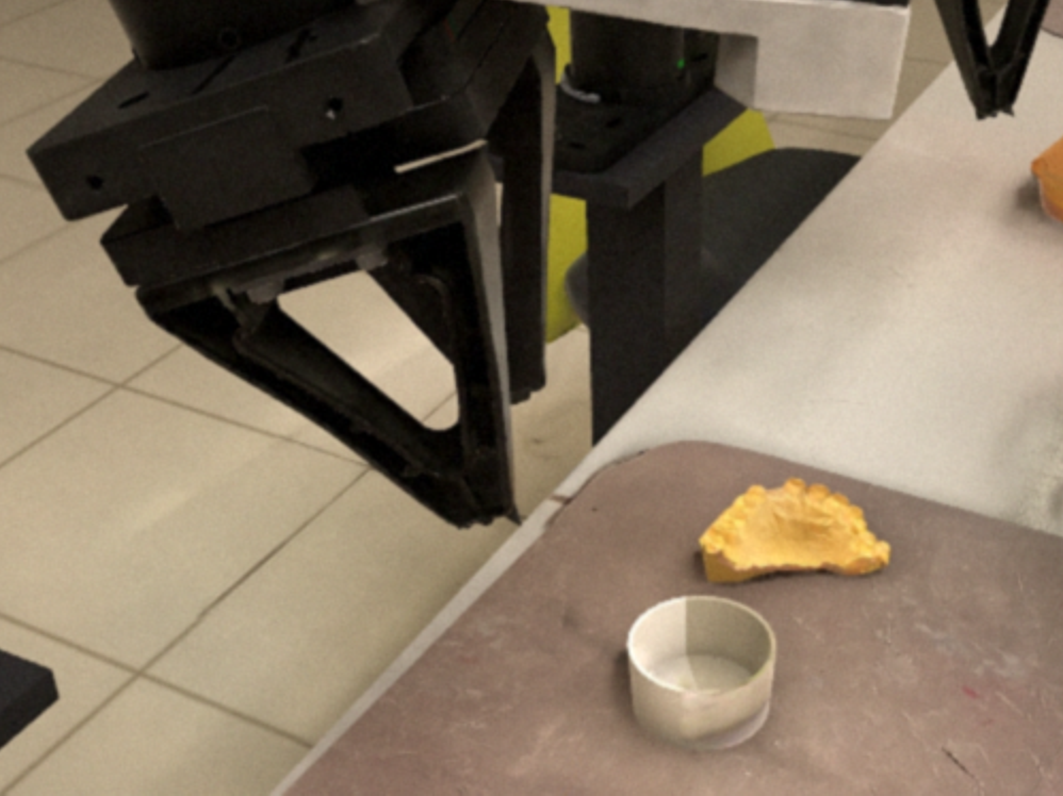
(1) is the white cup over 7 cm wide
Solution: No
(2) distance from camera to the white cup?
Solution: Somewhere near 51 cm.
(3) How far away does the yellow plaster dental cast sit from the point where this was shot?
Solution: I'd say 56 cm.
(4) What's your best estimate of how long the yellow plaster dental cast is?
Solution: Estimated 6 cm.
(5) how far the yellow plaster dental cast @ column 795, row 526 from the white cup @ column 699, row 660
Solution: About 7 cm apart.
